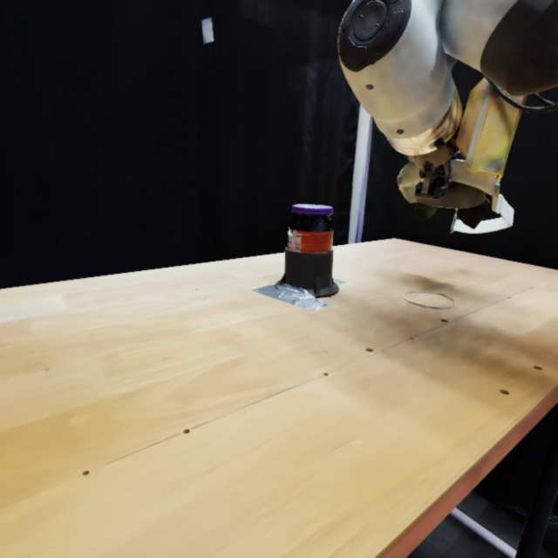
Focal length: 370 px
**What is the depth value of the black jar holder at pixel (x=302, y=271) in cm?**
Roughly 58.2 cm.

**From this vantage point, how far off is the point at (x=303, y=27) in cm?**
Roughly 104.6 cm.

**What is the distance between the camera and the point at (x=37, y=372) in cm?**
Roughly 34.4 cm.

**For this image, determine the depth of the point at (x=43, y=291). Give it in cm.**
Roughly 55.4 cm.

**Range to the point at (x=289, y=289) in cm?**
Roughly 59.3 cm.

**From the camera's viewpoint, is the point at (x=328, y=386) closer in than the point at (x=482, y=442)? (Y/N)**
N.

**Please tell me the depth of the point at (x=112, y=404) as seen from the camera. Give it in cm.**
Roughly 30.4 cm.

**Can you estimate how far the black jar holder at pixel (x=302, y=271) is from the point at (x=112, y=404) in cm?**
Roughly 34.7 cm.

